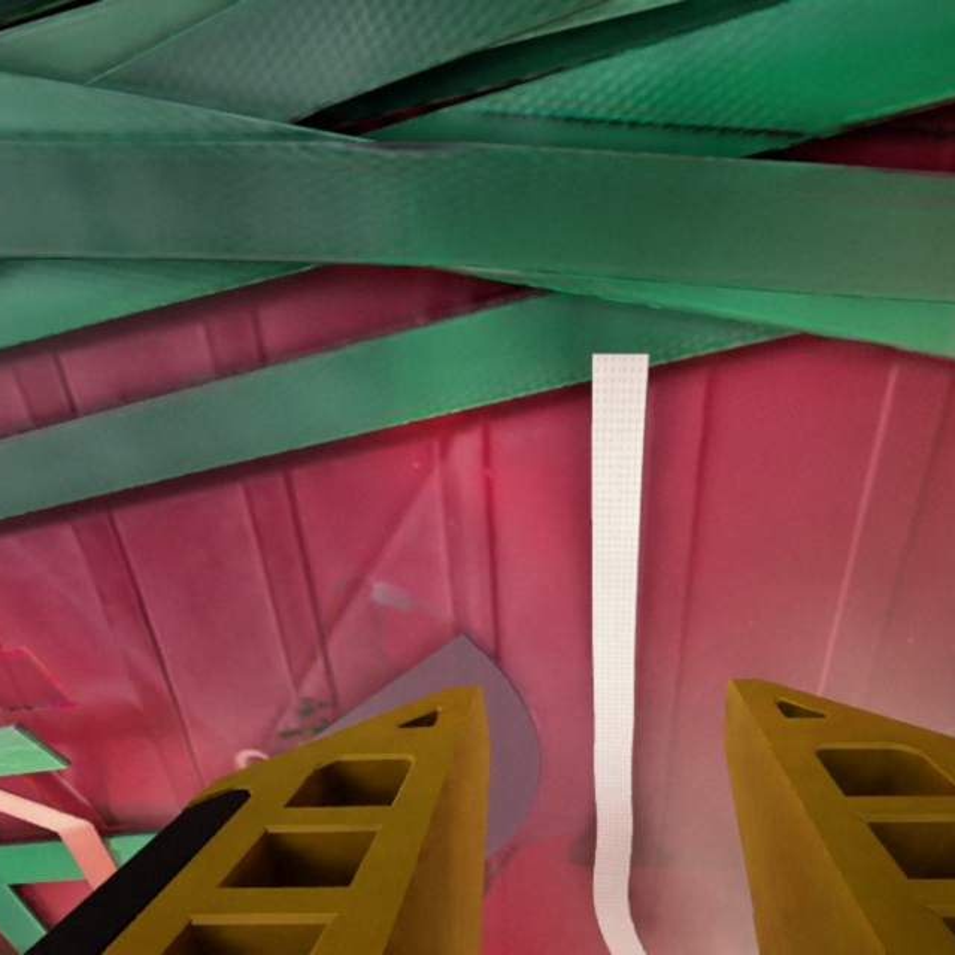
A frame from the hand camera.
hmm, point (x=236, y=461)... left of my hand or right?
Left, that's it.
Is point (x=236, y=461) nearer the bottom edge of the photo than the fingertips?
No.
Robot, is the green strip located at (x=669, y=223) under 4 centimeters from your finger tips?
No
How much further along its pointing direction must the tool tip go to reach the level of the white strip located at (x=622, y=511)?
About 3 centimeters, forward only.
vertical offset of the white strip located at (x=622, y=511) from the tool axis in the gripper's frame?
It's 2 centimeters up in the gripper's frame.
